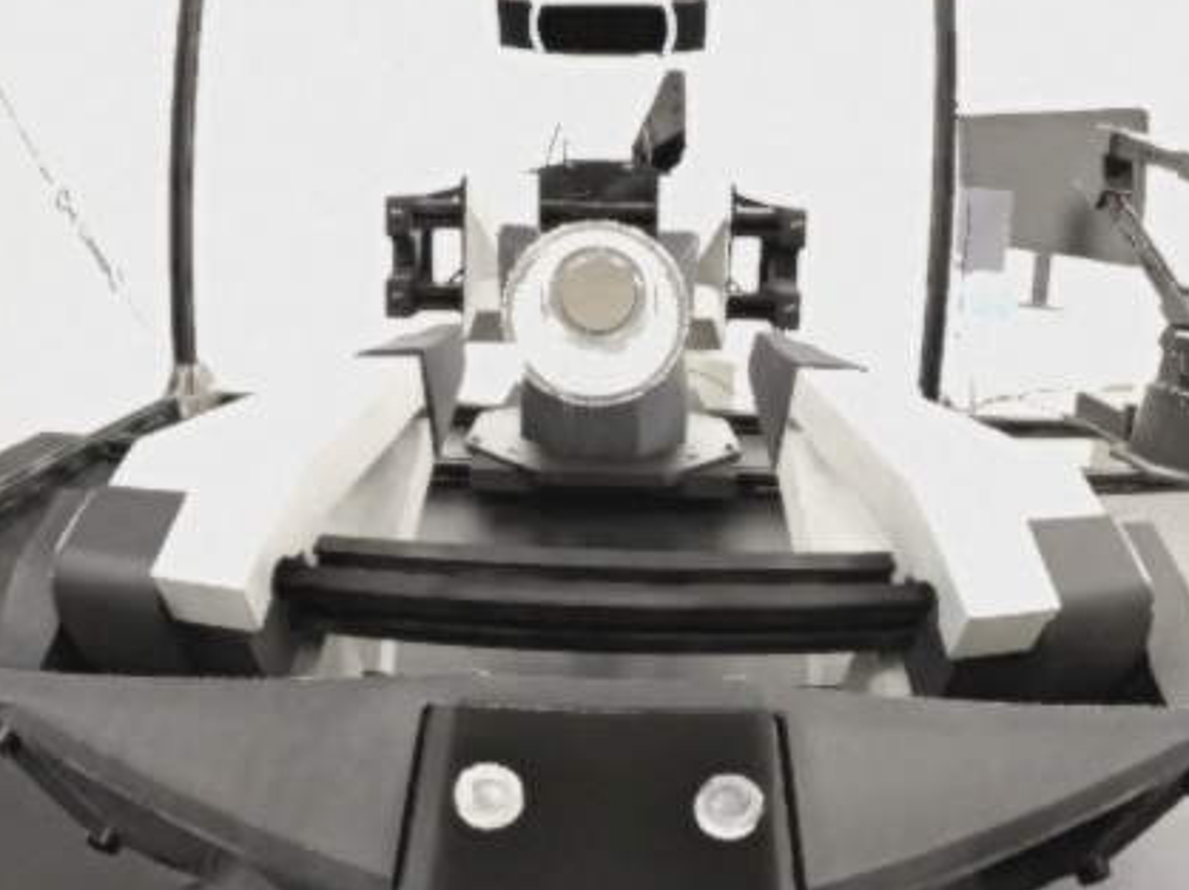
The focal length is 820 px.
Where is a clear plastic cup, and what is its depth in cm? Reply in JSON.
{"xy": [607, 288], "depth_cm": 22.4}
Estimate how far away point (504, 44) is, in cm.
32.5
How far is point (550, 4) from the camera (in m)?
0.306
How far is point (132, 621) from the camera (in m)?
0.076
